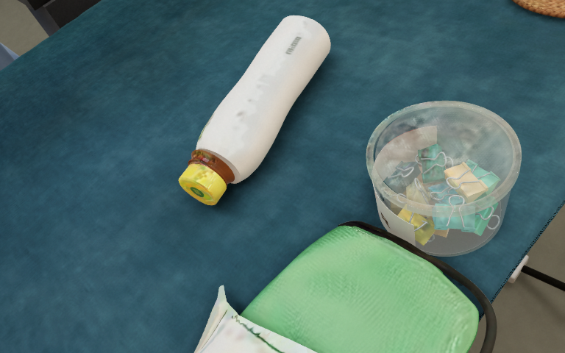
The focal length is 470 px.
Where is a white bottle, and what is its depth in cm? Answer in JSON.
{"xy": [288, 65], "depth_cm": 46.0}
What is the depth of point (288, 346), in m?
0.301
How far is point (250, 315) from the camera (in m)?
0.349
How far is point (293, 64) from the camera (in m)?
0.464
